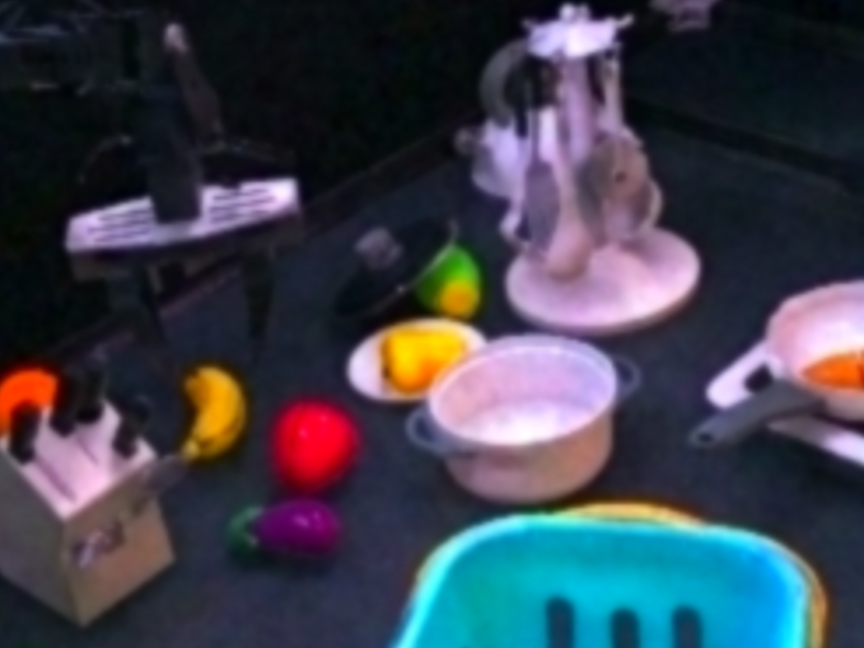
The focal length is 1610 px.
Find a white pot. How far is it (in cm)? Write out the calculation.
Location: (519, 432)
Opposite edges: (441, 371), (608, 455)
Apparent size = √((608 − 441)² + (455 − 371)²) = 187 px
Real size ≈ 12.1 cm
Depth = focal length × real size / apparent size = 1610 × 12.1 / 187 = 104.2 cm
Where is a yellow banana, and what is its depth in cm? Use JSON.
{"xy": [215, 425], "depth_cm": 108.3}
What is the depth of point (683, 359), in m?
1.088
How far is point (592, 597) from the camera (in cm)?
79.8
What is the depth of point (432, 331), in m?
1.159
